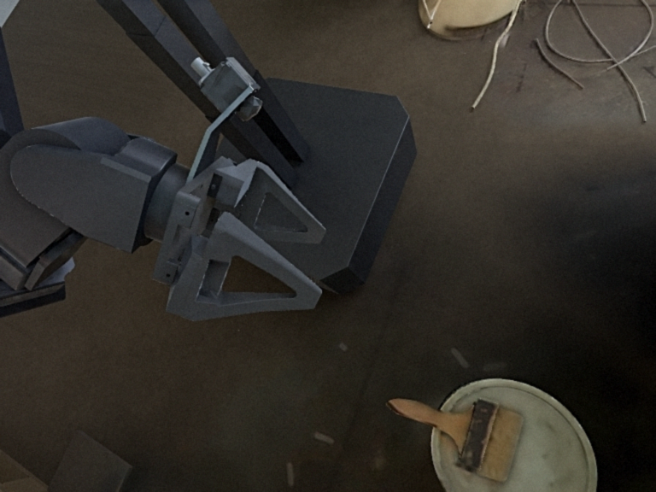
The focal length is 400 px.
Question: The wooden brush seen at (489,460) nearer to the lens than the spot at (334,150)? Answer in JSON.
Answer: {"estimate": true}

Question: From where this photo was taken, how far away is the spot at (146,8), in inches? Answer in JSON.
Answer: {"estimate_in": 25.7}

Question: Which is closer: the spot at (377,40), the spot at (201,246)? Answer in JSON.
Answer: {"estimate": "spot at (201,246)"}

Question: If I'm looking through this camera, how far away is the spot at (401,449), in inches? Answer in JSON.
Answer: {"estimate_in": 43.8}

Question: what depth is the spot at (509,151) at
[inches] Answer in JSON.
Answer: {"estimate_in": 50.3}

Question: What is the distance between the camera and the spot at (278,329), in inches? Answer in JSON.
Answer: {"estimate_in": 52.8}

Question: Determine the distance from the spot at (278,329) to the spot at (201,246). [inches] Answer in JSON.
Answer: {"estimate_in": 45.5}

